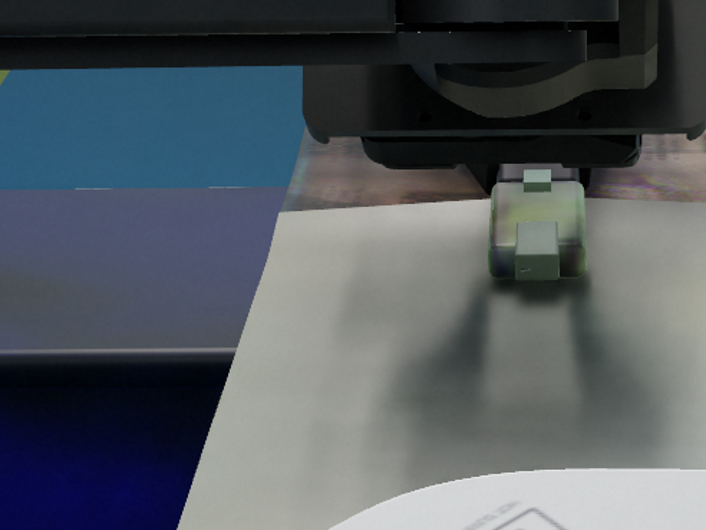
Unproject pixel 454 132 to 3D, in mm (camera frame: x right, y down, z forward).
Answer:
(25, -33, 854)

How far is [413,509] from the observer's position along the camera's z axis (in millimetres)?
523

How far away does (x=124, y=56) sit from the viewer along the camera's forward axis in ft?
2.229

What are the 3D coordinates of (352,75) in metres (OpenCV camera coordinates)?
(0.000, -0.048, 0.857)

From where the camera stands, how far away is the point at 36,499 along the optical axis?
1.869 meters

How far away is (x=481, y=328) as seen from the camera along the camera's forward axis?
908 mm

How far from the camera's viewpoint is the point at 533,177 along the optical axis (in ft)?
3.266

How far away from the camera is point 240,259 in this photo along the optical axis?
2002 millimetres

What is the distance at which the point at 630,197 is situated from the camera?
3.361 ft

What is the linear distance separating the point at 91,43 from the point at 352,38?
2.15 inches

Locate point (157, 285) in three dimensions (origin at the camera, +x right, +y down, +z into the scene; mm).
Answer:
(-113, 12, 1958)

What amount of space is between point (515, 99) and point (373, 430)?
0.292 feet

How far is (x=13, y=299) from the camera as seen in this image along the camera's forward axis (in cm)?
193.9

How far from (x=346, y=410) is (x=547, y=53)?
167 millimetres

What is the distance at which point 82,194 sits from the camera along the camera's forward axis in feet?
7.045
